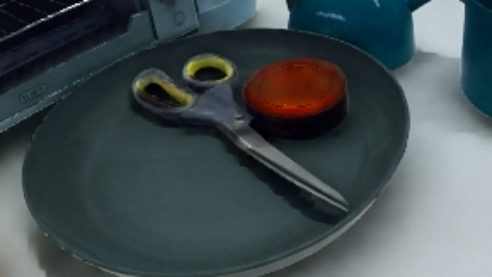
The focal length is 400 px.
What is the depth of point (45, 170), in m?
0.237
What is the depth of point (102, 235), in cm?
20.7
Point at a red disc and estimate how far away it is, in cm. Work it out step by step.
Location: (286, 102)
Edge pixels: (245, 106), (346, 93)
Apparent size = sqrt((346 - 245)^2 + (106 - 93)^2) = 102 px
Real size ≈ 6.8 cm
Depth = focal length * real size / apparent size = 400 * 6.8 / 102 = 26.7 cm
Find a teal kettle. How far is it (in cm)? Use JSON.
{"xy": [315, 5], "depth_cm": 33.0}
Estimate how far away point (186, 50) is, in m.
0.359
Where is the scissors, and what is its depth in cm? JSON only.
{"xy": [215, 107], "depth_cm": 28.5}
